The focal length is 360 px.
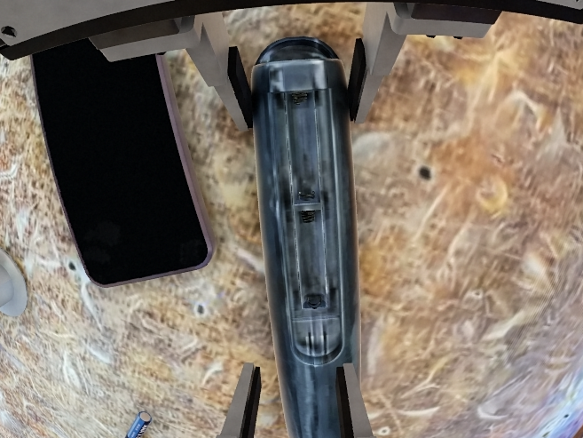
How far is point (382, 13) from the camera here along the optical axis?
0.084 meters

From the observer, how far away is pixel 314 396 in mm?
171

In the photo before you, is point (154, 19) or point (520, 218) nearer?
point (154, 19)

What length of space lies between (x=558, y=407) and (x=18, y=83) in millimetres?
462

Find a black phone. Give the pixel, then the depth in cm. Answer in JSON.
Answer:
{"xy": [126, 128], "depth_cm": 15.3}

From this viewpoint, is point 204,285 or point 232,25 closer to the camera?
point 232,25

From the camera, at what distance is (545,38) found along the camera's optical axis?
0.474ft

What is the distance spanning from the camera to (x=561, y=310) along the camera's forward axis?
0.189 metres

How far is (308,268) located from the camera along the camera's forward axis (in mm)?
168

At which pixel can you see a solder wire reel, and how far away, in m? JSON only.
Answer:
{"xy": [0, 279], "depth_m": 0.178}

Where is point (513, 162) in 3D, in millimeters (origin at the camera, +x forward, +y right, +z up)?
(164, 119, 28)

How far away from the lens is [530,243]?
0.176m

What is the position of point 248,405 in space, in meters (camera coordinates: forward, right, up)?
(0.122, -0.016, -0.071)

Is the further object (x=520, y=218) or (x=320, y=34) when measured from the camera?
(x=520, y=218)

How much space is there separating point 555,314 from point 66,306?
0.321 m

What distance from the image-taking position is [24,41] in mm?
61

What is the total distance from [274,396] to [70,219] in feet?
0.513

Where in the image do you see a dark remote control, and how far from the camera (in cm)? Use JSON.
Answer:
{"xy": [318, 163], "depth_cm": 14.8}

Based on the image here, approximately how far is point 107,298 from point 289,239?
0.120 meters

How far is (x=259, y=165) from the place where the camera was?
5.87 inches
